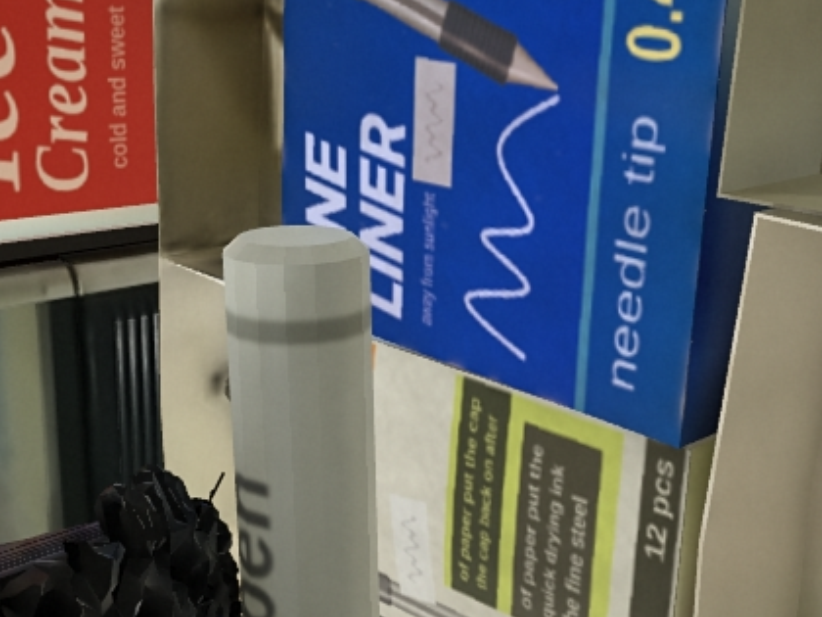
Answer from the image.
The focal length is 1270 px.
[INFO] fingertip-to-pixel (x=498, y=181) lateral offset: Left 11 millimeters.
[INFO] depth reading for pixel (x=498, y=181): 209 millimeters.
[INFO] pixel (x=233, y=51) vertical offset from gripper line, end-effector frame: Up 11 millimeters.
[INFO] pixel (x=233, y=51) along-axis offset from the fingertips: 203 millimeters.
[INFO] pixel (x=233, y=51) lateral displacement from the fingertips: Left 71 millimeters.
